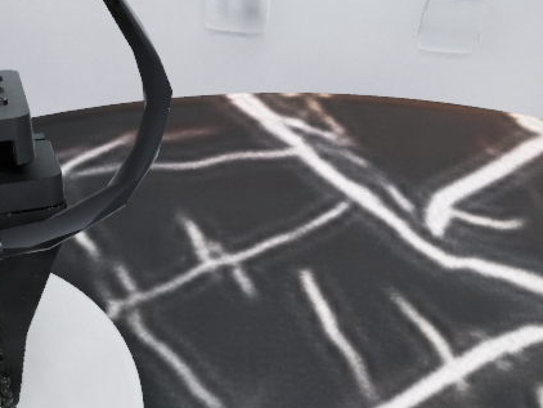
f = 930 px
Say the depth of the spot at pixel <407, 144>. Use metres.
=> Somewhere near 0.453 m.
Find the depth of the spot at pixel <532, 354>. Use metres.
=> Somewhere near 0.365 m.
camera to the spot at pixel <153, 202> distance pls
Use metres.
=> 0.408 m, roughly.
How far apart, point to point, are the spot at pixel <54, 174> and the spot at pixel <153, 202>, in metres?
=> 0.153 m or so.
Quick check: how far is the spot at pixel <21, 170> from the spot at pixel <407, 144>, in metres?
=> Approximately 0.237 m.
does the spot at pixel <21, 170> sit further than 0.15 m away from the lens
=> yes
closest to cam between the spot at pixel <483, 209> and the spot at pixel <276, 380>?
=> Closer: the spot at pixel <276, 380>
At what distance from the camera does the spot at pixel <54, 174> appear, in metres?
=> It's 0.255 m away.
